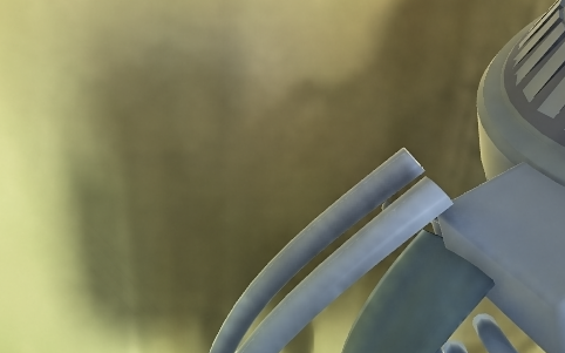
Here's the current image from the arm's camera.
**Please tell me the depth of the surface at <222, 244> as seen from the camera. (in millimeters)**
approximately 139mm

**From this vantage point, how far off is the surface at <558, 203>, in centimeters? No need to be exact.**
approximately 5cm

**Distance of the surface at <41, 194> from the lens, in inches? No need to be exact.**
approximately 5in

